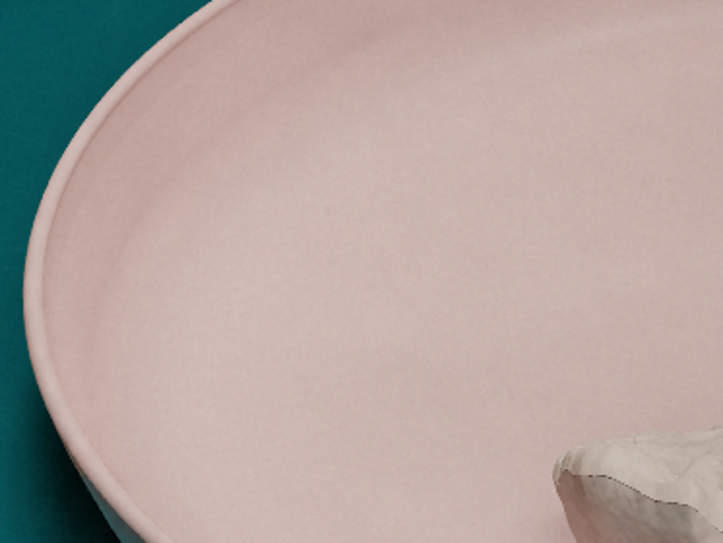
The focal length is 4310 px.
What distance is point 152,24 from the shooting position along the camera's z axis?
558mm

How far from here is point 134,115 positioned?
1.640 ft

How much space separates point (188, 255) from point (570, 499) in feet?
0.319

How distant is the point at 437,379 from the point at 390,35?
6.5 cm

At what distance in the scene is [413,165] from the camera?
20.44 inches

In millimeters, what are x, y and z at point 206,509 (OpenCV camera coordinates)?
(-17, 25, 463)

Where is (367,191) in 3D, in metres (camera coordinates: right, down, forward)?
(0.001, -0.010, 0.515)

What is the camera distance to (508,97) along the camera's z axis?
531 millimetres

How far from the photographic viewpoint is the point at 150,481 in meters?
0.465

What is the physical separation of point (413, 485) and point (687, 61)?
94 mm

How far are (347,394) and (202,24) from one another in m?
0.056

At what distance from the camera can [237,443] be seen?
1.551 ft

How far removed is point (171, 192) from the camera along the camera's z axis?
0.504 meters

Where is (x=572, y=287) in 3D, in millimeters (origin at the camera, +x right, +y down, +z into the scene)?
(24, 2, 496)

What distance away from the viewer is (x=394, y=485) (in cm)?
46.5

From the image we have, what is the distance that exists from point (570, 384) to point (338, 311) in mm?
31

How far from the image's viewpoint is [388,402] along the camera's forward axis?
478 millimetres
